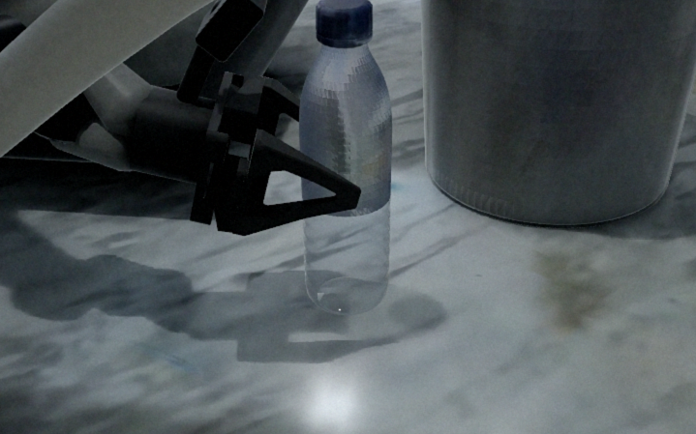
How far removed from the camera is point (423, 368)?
595 millimetres

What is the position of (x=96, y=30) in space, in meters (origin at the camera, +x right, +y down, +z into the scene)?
(-0.103, -0.077, 0.361)

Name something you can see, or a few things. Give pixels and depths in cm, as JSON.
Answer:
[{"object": "water bottle", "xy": [331, 248], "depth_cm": 58.9}]

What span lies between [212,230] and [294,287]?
0.370 feet

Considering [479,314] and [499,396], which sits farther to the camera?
[479,314]

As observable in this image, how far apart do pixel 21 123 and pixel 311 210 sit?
209mm

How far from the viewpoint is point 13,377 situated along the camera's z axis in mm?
594

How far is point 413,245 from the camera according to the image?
72.4 cm

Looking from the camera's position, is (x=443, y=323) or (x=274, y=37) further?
(x=274, y=37)

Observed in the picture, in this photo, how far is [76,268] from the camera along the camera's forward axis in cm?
70.5

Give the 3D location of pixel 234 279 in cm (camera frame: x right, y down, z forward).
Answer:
(-8.8, 4.9, 68.7)

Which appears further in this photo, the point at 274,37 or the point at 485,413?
the point at 274,37

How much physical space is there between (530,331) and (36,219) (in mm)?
434

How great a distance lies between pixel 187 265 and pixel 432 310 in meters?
0.201

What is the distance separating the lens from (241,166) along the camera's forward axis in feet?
1.760

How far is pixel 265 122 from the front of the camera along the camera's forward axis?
607mm

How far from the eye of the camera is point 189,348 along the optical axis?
61.7 centimetres

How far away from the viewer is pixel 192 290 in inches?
26.62
